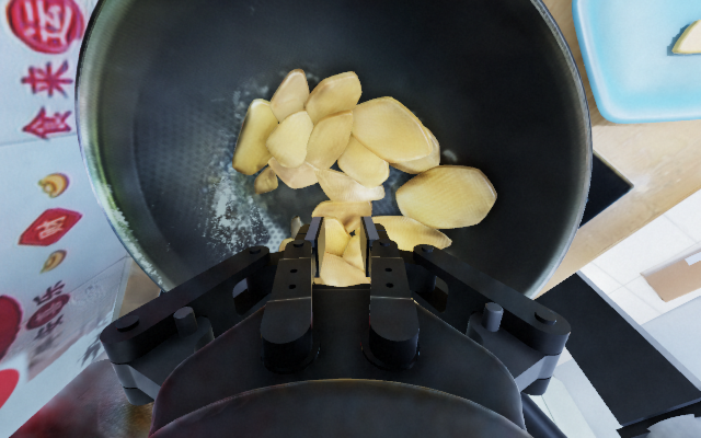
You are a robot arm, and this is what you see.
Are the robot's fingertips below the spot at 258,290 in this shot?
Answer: no
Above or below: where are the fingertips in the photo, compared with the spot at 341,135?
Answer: below
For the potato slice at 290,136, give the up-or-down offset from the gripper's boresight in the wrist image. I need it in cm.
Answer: 5.5 cm up
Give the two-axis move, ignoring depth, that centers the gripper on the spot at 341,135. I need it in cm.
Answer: 0.1 cm left, then 5.6 cm up
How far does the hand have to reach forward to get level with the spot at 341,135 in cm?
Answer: 7.1 cm
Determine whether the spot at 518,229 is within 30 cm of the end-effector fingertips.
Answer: yes
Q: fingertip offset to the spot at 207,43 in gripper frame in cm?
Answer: 8.0 cm left, then 11.0 cm up, then 3.9 cm forward
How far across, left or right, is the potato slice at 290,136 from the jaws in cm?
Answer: 4.2 cm left
